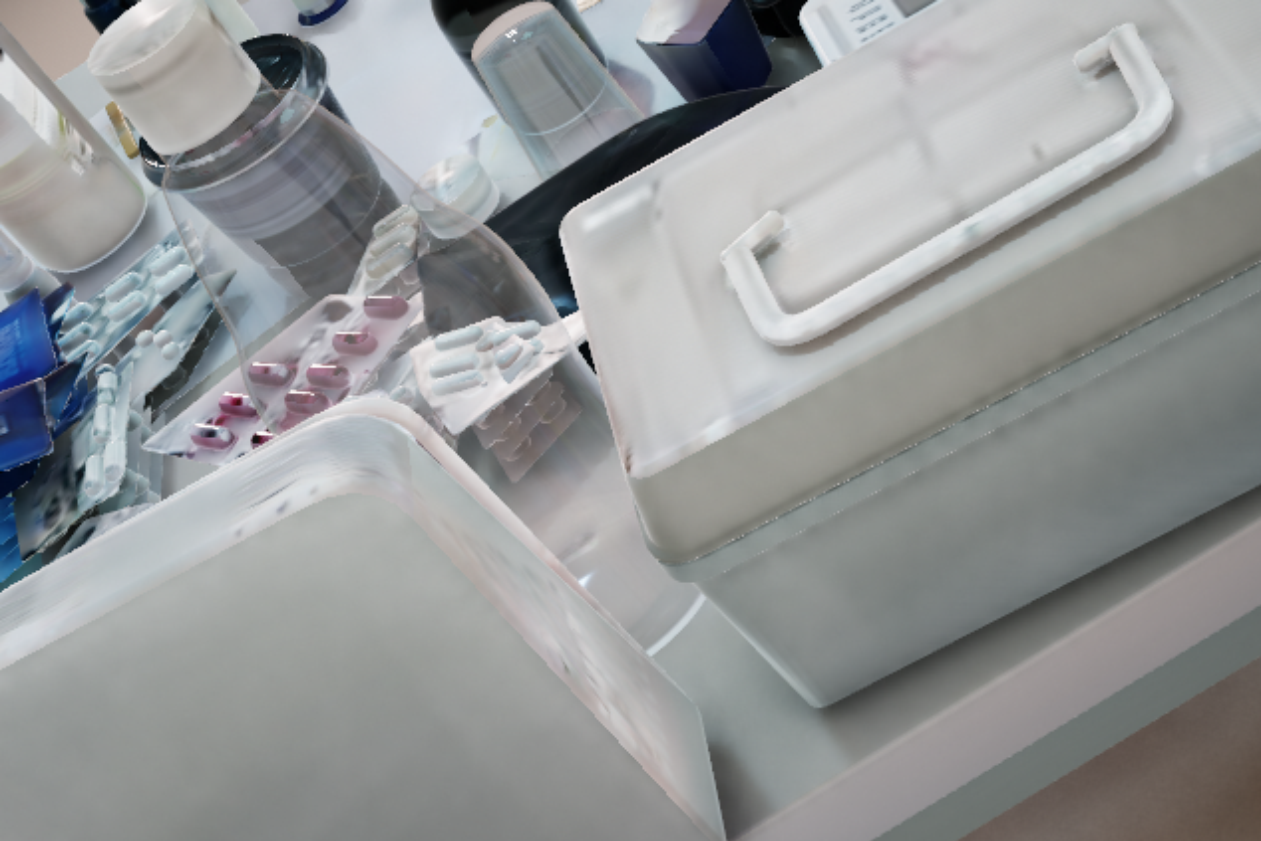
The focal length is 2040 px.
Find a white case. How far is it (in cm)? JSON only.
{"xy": [1212, 253], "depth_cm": 49.1}
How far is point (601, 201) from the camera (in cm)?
58.8
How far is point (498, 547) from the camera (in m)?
0.47
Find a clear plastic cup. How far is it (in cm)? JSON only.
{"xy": [563, 90], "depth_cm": 77.3}
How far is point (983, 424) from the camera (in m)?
0.51
